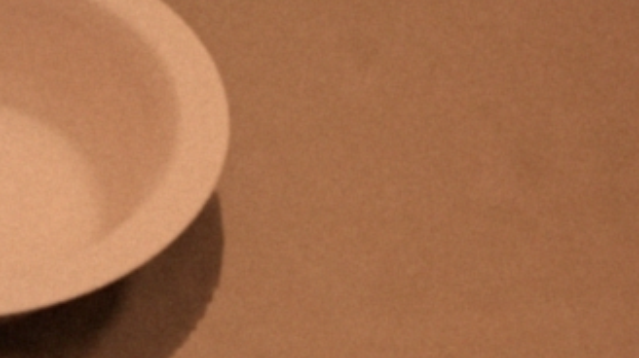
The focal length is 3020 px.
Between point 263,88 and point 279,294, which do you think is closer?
point 279,294

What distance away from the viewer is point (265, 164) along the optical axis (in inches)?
35.04

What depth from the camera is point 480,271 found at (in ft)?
2.835

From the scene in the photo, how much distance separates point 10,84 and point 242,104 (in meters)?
0.070

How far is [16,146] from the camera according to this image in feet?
2.895

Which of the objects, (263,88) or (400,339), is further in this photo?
(263,88)

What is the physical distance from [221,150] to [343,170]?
68 mm

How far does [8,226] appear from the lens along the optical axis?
0.858 metres

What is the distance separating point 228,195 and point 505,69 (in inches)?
4.14

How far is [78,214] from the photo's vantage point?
0.864 metres

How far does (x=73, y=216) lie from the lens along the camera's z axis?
86.3 cm

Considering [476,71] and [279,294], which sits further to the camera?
[476,71]

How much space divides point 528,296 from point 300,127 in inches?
3.65

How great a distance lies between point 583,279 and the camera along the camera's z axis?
2.839ft

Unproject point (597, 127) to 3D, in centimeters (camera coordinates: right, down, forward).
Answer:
(8.4, -1.6, 91.3)

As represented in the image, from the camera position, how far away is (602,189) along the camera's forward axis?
0.893 m

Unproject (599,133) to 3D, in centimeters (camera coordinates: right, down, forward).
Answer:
(8.4, -1.4, 91.2)

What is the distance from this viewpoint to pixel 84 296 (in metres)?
0.845

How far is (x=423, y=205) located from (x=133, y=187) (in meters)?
0.088

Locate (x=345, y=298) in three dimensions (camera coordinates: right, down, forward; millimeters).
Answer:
(7, 34, 852)

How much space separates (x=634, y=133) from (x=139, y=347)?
176 mm
